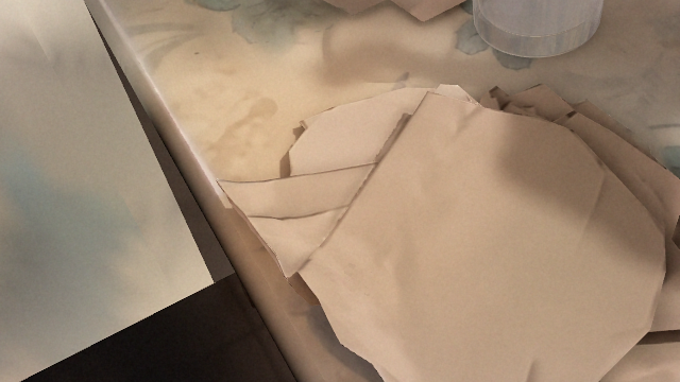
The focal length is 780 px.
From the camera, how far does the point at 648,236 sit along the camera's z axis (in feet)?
1.227

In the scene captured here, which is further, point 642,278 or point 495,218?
point 495,218

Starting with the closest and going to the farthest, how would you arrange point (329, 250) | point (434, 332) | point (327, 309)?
1. point (327, 309)
2. point (434, 332)
3. point (329, 250)

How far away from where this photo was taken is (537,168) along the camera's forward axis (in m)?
0.412

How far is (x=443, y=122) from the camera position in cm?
44.3

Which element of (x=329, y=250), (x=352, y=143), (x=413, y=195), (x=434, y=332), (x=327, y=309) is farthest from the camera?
(x=352, y=143)

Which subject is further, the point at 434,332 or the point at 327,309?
the point at 434,332

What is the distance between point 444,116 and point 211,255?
0.975 metres

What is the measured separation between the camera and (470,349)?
348mm

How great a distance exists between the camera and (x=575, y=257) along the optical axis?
1.221 feet

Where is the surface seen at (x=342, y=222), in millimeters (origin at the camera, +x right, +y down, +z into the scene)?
(1, 16, 404)

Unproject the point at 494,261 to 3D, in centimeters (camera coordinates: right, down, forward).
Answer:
(7.4, 3.4, 37.7)

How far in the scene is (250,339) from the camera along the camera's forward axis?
4.361 feet

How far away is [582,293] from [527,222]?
0.047 meters

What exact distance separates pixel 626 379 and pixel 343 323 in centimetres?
12.8

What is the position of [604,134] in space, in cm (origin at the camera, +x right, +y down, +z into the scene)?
(14.5, -3.1, 43.1)

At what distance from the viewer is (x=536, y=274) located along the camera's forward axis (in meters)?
0.369

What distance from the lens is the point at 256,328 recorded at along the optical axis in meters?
1.341

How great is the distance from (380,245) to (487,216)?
0.183 feet

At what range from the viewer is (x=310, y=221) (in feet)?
1.344

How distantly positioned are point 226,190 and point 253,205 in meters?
0.021

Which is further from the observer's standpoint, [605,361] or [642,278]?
[642,278]

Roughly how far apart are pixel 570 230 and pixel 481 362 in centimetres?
8.5
